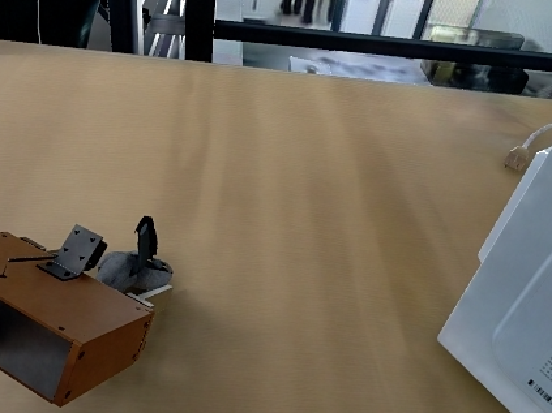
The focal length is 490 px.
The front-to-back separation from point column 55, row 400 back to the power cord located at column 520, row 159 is 46.3 cm.
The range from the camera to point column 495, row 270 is 40.6 cm.
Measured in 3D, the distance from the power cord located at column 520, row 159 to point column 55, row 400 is 70.8 cm.
